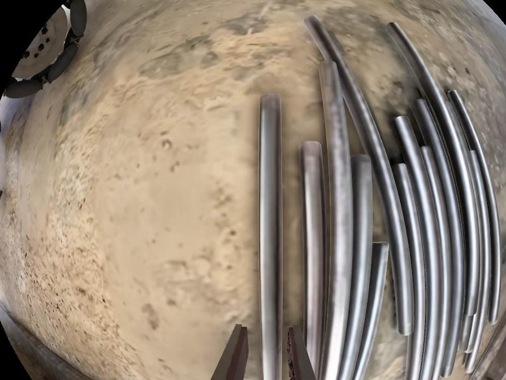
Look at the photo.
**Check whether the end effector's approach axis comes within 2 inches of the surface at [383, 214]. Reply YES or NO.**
NO

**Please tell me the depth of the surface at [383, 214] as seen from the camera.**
4 inches

